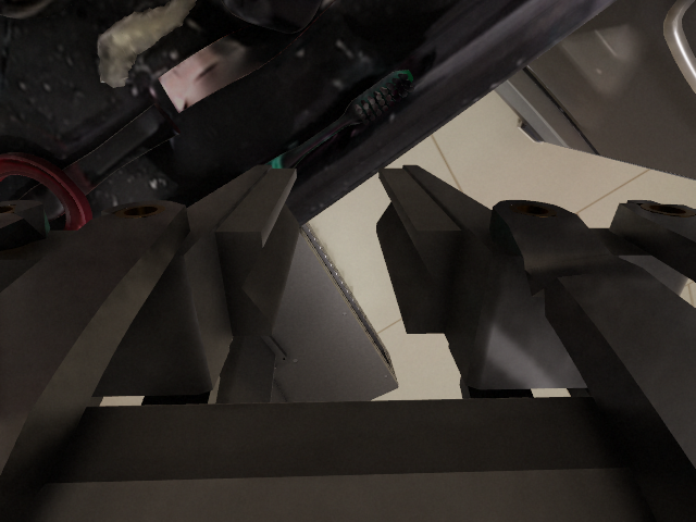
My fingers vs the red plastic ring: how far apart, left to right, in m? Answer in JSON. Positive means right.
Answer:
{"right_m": -0.140}
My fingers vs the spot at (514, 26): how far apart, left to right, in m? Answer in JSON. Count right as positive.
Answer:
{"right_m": 0.081}
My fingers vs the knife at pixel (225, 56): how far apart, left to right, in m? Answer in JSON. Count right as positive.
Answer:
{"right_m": -0.052}
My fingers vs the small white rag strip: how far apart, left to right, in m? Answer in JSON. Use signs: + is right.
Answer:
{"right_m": -0.094}
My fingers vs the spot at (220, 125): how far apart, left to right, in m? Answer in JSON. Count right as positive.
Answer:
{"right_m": -0.061}
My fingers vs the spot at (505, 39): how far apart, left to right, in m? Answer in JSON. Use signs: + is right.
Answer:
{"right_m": 0.077}
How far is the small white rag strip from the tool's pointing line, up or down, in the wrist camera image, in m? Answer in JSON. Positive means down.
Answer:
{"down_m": -0.052}
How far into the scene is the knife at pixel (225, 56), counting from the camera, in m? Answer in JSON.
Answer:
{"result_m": 0.163}
